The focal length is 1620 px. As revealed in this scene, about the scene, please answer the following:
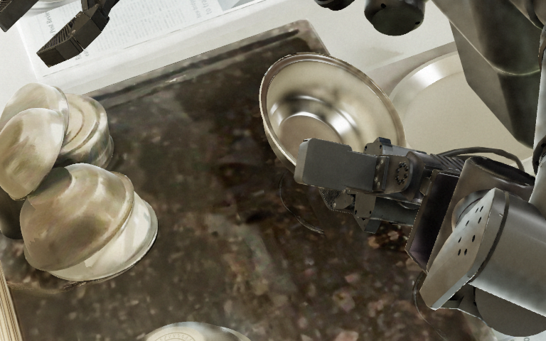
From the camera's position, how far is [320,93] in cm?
192.6

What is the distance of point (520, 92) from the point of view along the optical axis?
1692 millimetres

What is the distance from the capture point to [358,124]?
192.8 centimetres

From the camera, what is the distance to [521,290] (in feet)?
4.06

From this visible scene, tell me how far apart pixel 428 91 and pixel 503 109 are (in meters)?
1.22

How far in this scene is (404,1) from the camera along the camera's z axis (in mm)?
1986

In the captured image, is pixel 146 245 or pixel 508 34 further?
pixel 146 245

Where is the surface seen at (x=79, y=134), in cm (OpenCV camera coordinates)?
(-24.8, -4.6, 207.5)

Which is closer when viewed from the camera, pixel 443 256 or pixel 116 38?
pixel 443 256

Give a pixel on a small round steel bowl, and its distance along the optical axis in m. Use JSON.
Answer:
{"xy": [38, 143], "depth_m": 1.923}

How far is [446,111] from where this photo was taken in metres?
2.91

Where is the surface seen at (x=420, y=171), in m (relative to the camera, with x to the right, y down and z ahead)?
(0.142, 0.001, 1.563)

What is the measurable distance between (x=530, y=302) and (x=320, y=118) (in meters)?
0.71

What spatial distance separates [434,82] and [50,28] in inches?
31.55

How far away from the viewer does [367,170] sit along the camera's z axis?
1.62 m

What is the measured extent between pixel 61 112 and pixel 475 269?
0.90 meters

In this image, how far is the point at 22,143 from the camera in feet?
6.32

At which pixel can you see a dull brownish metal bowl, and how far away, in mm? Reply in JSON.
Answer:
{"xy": [57, 240], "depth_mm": 1913}

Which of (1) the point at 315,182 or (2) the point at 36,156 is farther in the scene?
(2) the point at 36,156
